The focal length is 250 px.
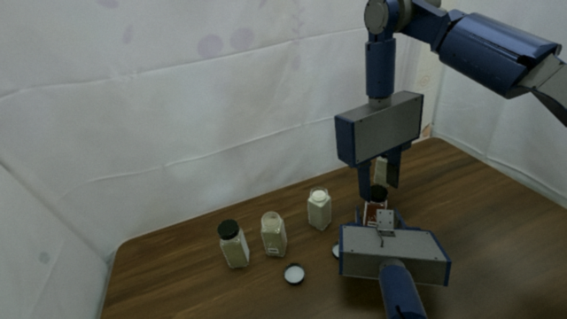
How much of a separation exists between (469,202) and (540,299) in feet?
0.707

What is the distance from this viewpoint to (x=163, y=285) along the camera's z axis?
516mm

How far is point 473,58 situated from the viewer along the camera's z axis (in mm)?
276

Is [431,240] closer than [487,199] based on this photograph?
Yes

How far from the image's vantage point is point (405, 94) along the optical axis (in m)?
0.446

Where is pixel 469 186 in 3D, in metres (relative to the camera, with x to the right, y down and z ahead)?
(0.460, 0.067, 0.631)

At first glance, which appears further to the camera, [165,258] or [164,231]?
[164,231]

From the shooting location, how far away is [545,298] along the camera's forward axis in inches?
16.60

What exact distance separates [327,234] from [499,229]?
0.354 metres

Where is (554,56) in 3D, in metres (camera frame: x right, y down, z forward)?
(0.254, -0.097, 0.239)

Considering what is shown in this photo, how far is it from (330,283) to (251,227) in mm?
222

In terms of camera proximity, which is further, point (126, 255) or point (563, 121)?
point (126, 255)

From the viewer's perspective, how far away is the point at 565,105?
0.229m

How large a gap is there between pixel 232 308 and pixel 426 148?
67.9cm

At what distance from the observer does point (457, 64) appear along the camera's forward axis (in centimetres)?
29.6

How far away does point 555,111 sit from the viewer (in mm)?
244

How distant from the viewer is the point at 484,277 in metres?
0.458

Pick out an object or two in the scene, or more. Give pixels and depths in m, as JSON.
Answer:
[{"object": "clear spice jar", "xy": [239, 249], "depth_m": 0.489}]
